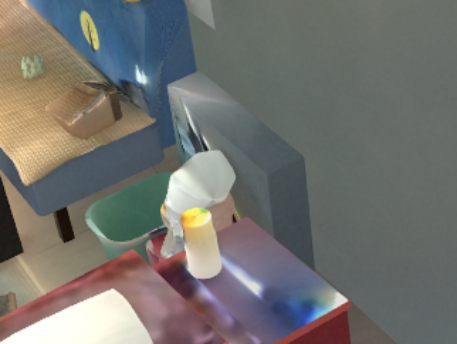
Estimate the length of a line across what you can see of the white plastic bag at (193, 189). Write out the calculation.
Physical span ≈ 23.8 cm
Endpoints: (171, 209), (228, 160)
Span in pixels = √((228 − 171)² + (209 − 160)²) = 75 px
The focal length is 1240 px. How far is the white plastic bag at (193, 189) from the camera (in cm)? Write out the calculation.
Distance = focal length × physical span ÷ span in pixels = 1240 × 23.8 ÷ 75 = 393.5 cm
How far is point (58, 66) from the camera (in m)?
4.62
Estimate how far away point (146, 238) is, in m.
3.99
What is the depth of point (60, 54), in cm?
467.9
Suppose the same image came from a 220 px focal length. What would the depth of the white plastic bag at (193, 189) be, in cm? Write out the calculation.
Distance = focal length × physical span ÷ span in pixels = 220 × 23.8 ÷ 75 = 69.8 cm
